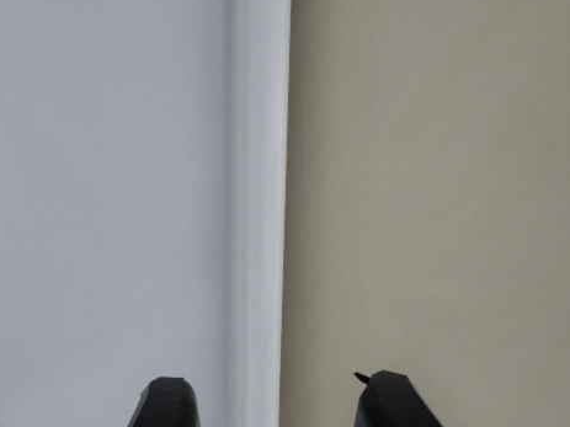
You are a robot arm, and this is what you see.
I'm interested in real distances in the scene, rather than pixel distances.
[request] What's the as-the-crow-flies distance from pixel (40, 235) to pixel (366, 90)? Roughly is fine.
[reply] approx. 9 centimeters
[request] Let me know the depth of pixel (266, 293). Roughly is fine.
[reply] approx. 15 centimeters
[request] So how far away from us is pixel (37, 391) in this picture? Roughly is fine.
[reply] approx. 23 centimeters
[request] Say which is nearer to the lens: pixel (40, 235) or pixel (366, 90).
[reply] pixel (366, 90)
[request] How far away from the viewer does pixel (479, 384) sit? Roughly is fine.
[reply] approx. 15 centimeters
